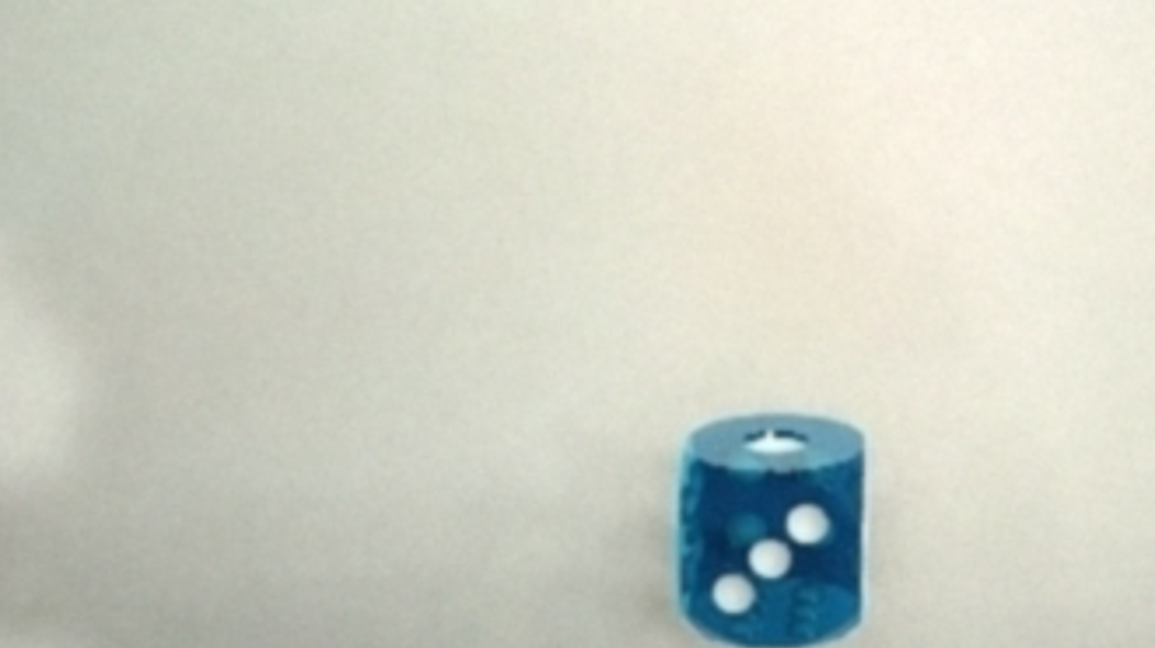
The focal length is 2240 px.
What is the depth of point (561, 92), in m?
0.151
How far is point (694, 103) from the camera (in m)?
0.151
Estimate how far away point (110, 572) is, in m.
0.156
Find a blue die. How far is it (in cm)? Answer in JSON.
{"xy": [761, 492], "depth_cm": 14.2}
